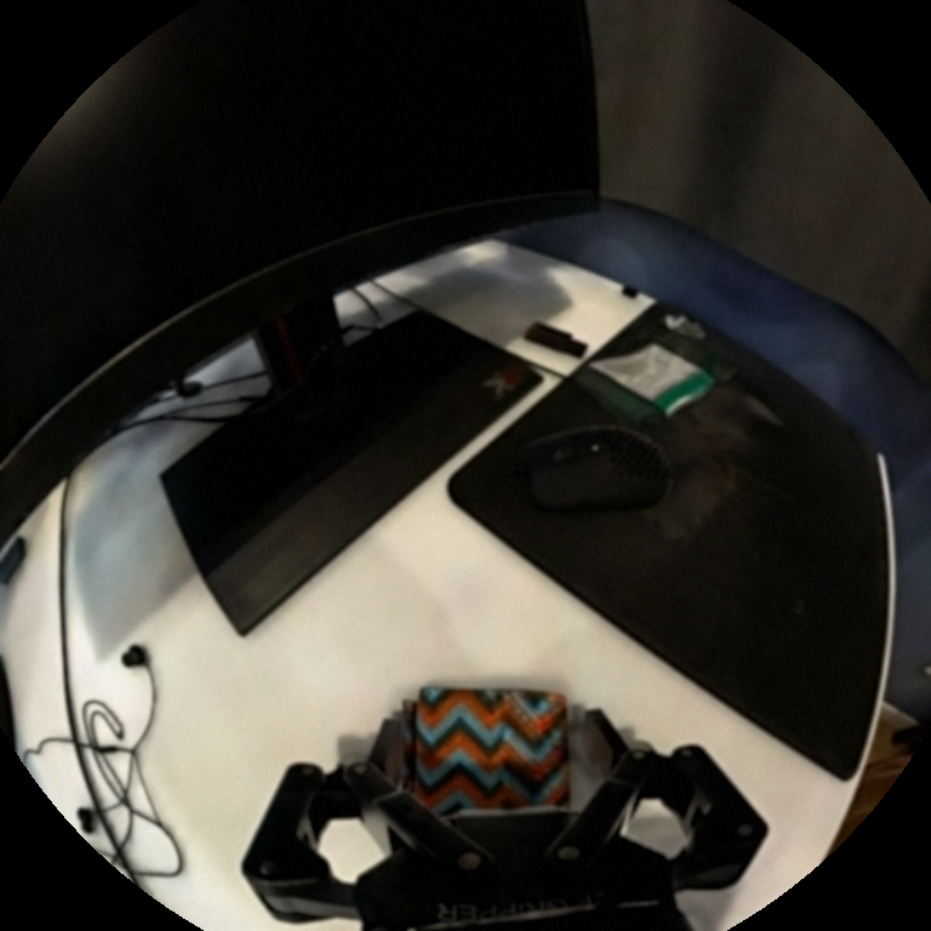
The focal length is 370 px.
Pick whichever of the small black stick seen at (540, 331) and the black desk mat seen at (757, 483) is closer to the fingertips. the black desk mat
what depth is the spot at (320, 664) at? 0.172m
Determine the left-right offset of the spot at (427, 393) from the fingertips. left: 0.044m
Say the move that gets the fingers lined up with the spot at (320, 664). left: 0.094m, up: 0.018m
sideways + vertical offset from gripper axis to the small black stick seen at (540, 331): right: 0.060m, up: 0.280m
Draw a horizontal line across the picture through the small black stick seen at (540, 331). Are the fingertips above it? no
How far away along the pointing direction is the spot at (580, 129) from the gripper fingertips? 0.014m
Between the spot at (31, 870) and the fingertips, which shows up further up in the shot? the fingertips
